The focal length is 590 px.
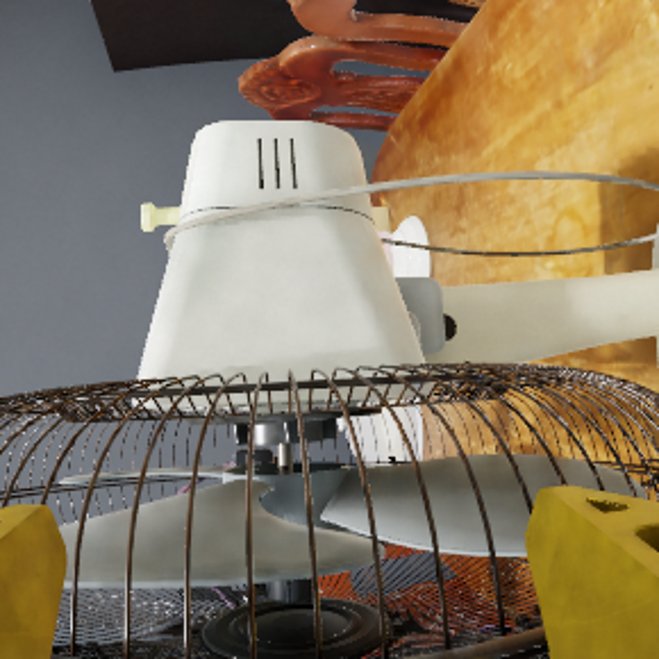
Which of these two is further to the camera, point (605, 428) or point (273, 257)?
point (605, 428)

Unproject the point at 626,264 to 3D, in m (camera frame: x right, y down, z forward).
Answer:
(0.296, -0.067, 0.533)

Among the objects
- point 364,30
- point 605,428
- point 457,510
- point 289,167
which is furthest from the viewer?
point 364,30

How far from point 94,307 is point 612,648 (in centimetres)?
196.2

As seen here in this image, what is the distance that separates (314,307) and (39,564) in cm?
19.3

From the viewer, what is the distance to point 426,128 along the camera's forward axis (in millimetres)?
1007

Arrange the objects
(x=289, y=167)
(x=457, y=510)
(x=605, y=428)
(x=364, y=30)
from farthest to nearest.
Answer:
(x=364, y=30) → (x=605, y=428) → (x=289, y=167) → (x=457, y=510)

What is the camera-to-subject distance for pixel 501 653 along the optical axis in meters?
0.09

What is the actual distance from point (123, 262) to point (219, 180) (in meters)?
1.73

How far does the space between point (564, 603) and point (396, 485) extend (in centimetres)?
20.1

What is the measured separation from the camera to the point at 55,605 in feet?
0.28

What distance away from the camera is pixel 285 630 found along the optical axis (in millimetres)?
278

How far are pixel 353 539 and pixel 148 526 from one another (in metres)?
0.07

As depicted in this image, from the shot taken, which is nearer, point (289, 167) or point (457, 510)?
point (457, 510)

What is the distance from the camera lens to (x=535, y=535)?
93 mm

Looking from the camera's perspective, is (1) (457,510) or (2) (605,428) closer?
(1) (457,510)

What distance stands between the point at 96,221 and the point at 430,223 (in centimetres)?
127.5

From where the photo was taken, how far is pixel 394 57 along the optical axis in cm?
90.0

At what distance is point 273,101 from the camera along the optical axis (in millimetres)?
1115

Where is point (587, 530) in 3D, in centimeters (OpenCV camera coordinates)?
(3.7, 2.8, 7.5)

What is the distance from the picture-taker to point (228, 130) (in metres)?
0.28

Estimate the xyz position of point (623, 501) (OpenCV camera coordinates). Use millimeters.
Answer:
(46, 26, 80)

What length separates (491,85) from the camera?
2.448ft
